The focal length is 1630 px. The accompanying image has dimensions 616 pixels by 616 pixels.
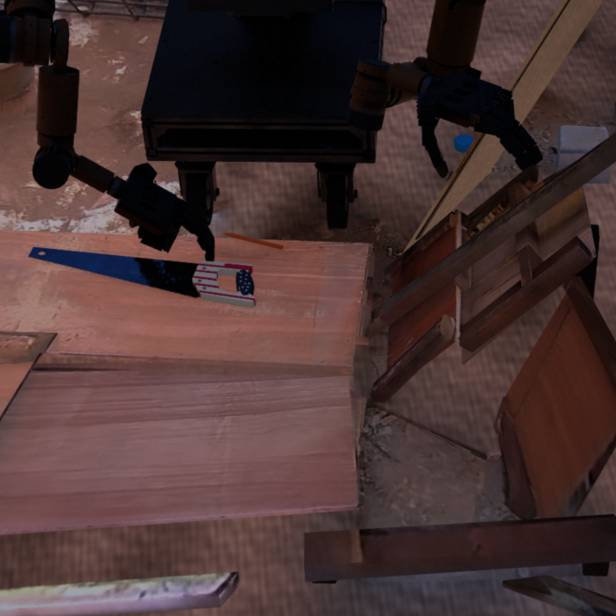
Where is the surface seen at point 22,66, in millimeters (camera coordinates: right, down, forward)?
(-761, -643, 4339)

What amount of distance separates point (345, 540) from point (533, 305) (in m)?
0.62

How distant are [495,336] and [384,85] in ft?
1.89

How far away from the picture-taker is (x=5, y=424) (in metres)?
3.37

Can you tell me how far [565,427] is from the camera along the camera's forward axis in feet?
10.73

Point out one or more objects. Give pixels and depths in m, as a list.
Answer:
- brown wooden beam (500,542): 3.155 m
- light tan wooden board (531,78): 3.521 m
- hand saw (134,271): 3.697 m

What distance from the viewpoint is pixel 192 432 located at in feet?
10.91

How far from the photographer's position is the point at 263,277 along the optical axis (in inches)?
144.71

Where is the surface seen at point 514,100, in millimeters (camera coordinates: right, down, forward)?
(450, -452, 3542)

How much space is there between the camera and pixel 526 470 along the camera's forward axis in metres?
3.37

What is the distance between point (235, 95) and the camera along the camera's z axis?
375.1 centimetres

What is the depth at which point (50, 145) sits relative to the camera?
3.43 meters

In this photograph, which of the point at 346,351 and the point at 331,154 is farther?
the point at 331,154

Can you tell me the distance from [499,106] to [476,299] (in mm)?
462

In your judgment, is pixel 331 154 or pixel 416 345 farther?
pixel 331 154

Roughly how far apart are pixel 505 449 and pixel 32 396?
100.5cm

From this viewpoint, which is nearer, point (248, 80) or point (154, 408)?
point (154, 408)

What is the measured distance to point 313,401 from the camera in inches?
133.62
